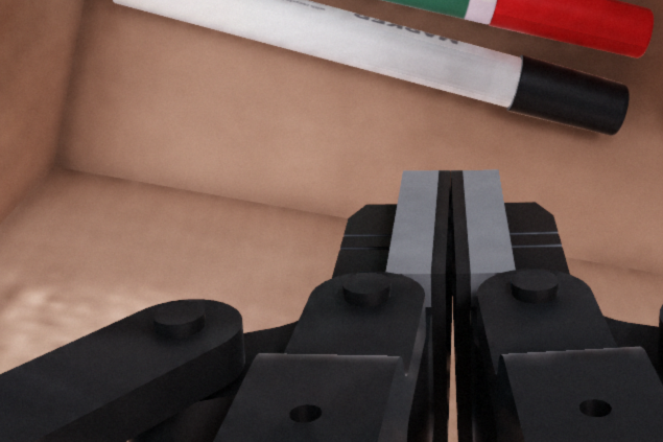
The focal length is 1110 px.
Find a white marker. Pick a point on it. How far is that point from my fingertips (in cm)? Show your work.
Where the fingertips would meet: pixel (451, 253), depth ≈ 15.4 cm
White marker: pixel (344, 30), depth ≈ 30.0 cm
Ahead = object depth - fingertip depth = 30.0 - 15.4 = 14.6 cm
Right of the fingertips ≈ -3.2 cm
Down from the fingertips ≈ -3.6 cm
Distance = sqrt(ahead^2 + right^2 + down^2) = sqrt(14.6^2 + (-3.2)^2 + (-3.6)^2) = 15.4 cm
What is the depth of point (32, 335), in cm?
23.7
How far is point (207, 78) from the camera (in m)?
0.317
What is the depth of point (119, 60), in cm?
31.5
